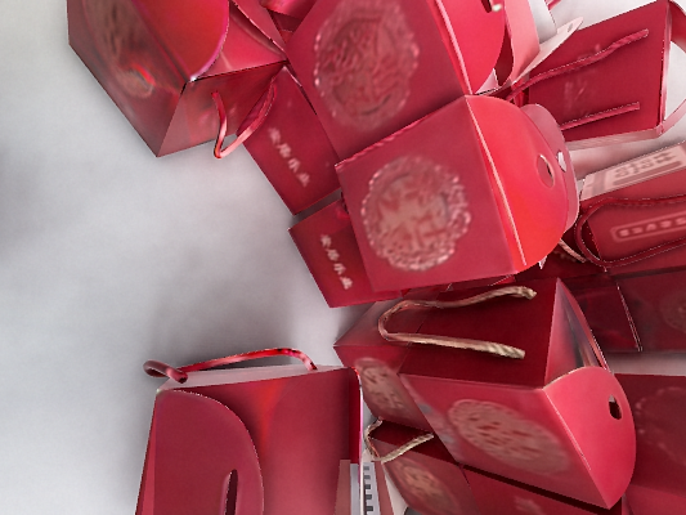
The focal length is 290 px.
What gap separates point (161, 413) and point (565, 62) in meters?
0.382

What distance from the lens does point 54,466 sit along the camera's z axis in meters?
0.157

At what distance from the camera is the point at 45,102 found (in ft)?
0.609

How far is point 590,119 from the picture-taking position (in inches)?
9.38

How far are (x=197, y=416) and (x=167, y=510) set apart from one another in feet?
0.108

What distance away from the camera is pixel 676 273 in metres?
0.280

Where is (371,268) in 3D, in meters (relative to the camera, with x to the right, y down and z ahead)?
(0.019, 0.007, 0.195)

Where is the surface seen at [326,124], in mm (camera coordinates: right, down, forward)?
(-11, -92, 201)

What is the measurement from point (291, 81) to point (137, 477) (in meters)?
0.268

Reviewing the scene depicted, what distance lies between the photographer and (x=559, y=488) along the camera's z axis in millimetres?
167

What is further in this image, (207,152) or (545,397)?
(207,152)

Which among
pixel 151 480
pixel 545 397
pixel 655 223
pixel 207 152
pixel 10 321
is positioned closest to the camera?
pixel 151 480

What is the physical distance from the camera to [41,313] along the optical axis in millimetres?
165

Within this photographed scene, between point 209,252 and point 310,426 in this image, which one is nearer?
point 310,426

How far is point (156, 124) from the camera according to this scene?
193mm

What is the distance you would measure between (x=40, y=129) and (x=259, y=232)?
0.482 feet

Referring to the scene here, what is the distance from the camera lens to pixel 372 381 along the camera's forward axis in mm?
266
